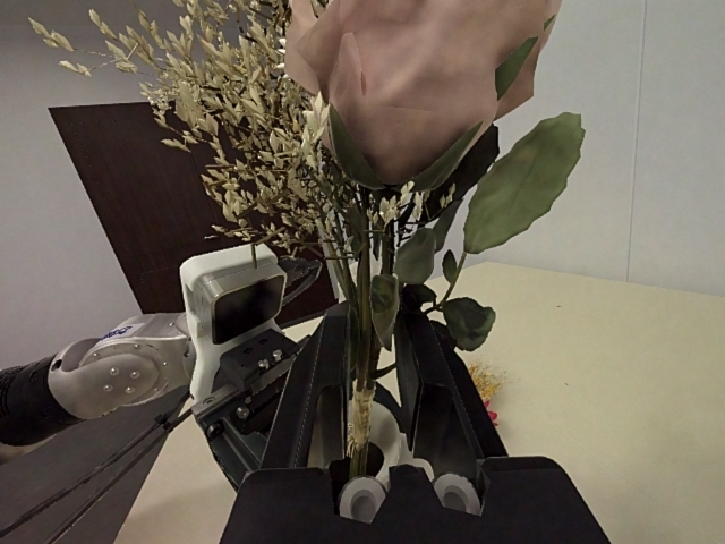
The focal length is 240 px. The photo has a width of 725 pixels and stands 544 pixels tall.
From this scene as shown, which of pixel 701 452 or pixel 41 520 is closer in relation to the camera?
pixel 701 452

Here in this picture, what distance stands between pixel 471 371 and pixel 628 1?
0.616 m

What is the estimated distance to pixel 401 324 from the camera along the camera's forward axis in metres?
0.077

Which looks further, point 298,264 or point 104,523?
point 104,523

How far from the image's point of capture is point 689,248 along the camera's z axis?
38.8 centimetres

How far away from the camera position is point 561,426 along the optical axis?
231 mm

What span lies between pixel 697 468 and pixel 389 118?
331mm

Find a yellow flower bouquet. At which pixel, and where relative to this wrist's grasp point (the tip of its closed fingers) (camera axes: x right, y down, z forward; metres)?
(476, 380), offset (0.129, 0.110, 0.172)

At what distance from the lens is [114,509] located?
1010mm

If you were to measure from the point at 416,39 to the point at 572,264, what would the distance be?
2.285ft

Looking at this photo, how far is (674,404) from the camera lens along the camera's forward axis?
0.230 m

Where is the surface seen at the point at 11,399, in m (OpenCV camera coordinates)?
(-0.231, 0.084, 0.160)

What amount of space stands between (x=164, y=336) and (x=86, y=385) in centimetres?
5.3

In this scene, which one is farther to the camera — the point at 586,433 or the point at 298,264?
the point at 586,433

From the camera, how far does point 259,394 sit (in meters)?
0.139

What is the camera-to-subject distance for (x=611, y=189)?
0.456 m

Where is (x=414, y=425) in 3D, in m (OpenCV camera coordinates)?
(0.013, 0.038, 0.060)

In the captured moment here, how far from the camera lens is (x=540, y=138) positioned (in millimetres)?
58
